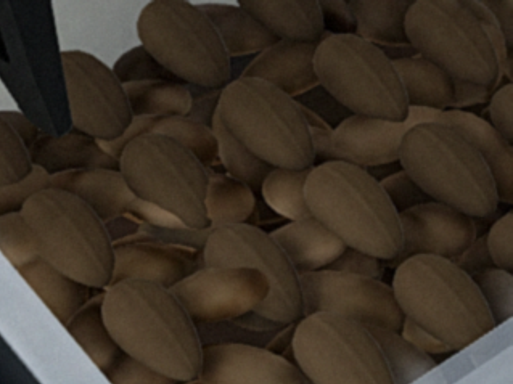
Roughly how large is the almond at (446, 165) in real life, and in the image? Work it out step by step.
True size ≈ 2.3 cm
Edges: (409, 128), (493, 212)
Size in the image = √((493 - 409)² + (212 - 128)²) = 119 px
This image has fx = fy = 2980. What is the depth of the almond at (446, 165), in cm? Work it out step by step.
Distance from the camera = focal length · true size / size in the image = 2980 · 2.3 / 119 = 57.6 cm
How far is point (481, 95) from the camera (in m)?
0.584
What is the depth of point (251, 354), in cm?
53.3
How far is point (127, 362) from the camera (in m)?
0.534
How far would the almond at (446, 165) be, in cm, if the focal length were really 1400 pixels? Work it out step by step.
Distance from the camera = focal length · true size / size in the image = 1400 · 2.3 / 119 = 27.1 cm
